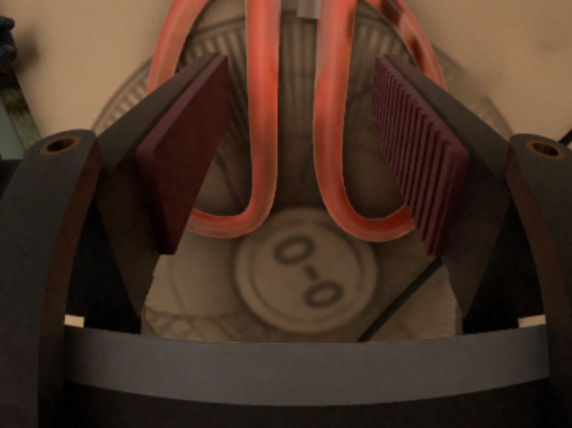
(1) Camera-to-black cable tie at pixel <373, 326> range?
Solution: 15.1 centimeters.
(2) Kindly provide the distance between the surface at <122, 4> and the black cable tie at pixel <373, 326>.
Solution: 16.0 centimeters.
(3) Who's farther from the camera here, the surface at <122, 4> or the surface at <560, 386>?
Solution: The surface at <122, 4>.
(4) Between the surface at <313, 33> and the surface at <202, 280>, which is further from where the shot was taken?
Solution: The surface at <202, 280>.
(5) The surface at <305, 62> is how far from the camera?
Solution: 12.9 centimeters.
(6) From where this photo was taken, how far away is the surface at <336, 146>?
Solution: 12.5 centimeters.
